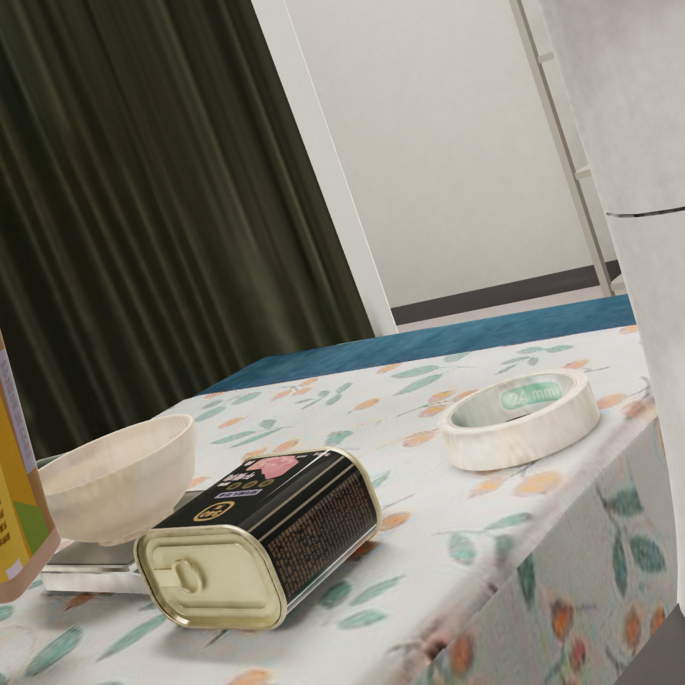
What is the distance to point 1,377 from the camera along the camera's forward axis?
506 mm

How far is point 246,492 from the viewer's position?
517 mm

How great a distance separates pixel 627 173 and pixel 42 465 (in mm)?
702

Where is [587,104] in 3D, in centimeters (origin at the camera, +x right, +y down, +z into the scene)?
(6.9, -6.7, 28.6)

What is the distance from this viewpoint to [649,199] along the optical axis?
27.8cm

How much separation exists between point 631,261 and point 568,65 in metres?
0.06

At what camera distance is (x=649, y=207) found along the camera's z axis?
0.916 feet

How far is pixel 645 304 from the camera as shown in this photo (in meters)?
0.30

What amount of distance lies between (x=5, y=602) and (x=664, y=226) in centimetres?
38.6

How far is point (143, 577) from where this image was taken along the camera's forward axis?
1.732 feet

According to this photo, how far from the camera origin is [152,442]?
0.70 metres

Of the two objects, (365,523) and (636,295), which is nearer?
(636,295)

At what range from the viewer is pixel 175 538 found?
0.51 metres

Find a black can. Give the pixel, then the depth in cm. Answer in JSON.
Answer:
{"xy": [298, 531], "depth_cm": 48.8}

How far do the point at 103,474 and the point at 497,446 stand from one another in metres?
0.28

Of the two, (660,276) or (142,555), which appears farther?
(142,555)

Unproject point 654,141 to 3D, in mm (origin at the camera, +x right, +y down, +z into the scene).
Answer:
(82, -53, 268)

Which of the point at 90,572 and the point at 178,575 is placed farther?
the point at 90,572
